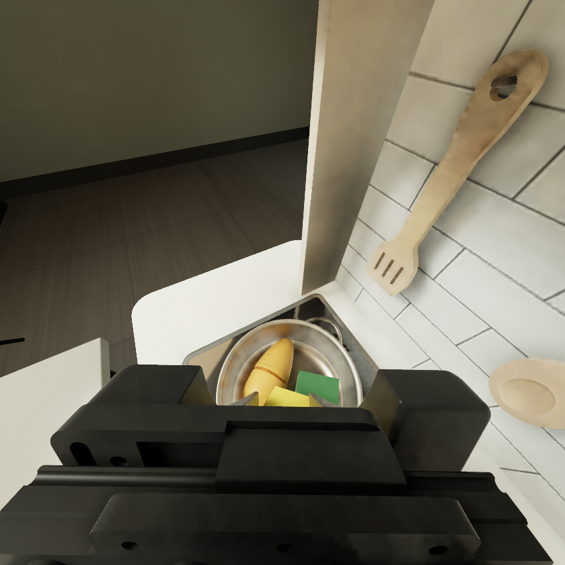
1. The orange toy food near [280, 366] is less than 10cm from camera, true?
No.
2. I need to know which is nearer the camera, the wooden slotted spatula near [470, 129] or pixel [559, 438].
The wooden slotted spatula near [470, 129].
3. Which of the wooden spoon near [562, 395] and pixel [111, 31] is at the greater distance from the camera?
Pixel [111, 31].
4. Pixel [559, 438] and the wooden spoon near [562, 395]: distance?
6.5cm.
5. How far into the scene is pixel [180, 471], counting from the camera?
3.7cm.
6. Depth of pixel [113, 77] from the viewer?
123.3cm.
7. how far away is the wooden slotted spatula near [470, 129] from the orange toy food near [280, 366]
20.9cm.
8. Find the depth of pixel [543, 219].
10.7cm.
